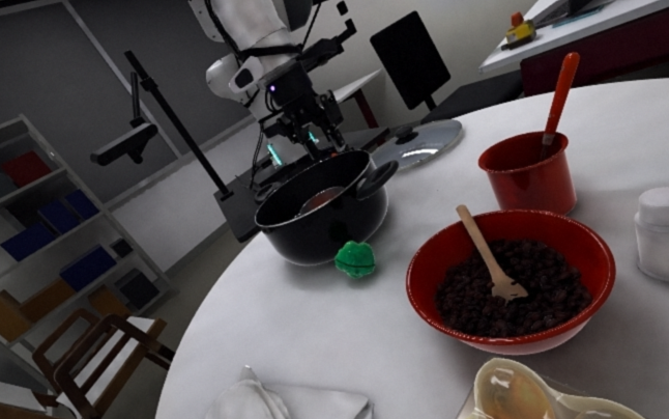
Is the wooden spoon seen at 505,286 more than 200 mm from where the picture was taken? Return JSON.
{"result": true}

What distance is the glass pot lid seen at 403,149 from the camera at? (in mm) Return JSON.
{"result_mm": 724}

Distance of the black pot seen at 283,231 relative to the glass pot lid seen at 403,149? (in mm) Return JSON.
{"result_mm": 376}

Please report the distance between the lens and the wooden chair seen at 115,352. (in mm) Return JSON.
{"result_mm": 1222}

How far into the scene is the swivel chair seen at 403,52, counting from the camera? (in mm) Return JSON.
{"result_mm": 1808}

